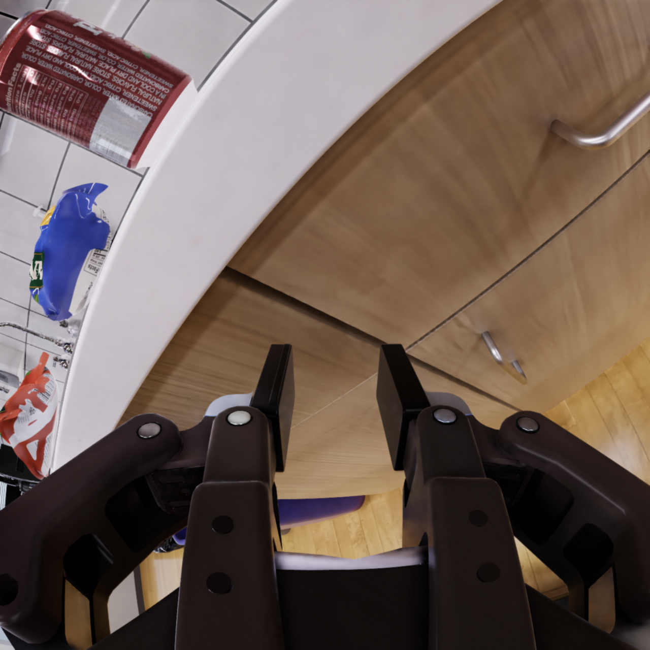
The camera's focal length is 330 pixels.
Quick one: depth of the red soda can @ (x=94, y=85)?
0.089 metres
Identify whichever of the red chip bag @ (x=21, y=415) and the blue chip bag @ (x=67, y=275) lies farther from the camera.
the red chip bag
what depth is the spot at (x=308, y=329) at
0.194 metres
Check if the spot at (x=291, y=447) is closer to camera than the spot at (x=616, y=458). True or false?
true
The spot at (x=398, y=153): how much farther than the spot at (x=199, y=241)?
0.021 metres
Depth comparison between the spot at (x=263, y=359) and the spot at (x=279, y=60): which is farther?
the spot at (x=263, y=359)
